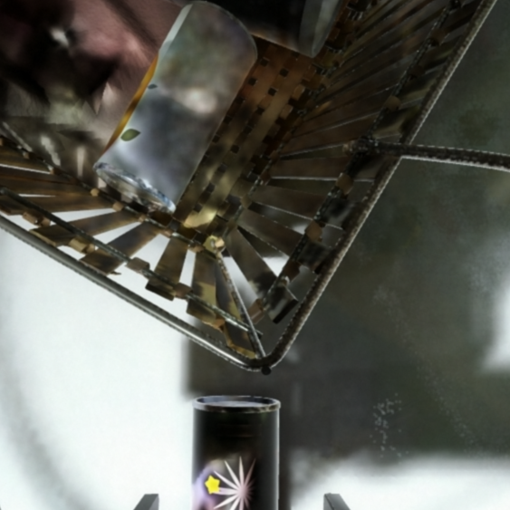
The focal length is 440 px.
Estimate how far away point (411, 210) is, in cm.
23.9
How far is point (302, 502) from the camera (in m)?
0.228
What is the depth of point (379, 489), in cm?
22.7
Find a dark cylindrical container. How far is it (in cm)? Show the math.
Position in the image: (242, 449)
Edge pixels: (190, 492), (277, 493)
Apparent span = √((277 - 190)² + (493 - 492)²) = 87 px
True span ≈ 4.0 cm
Distance from the camera = focal length · true span / apparent span = 440 · 4.0 / 87 = 20.2 cm
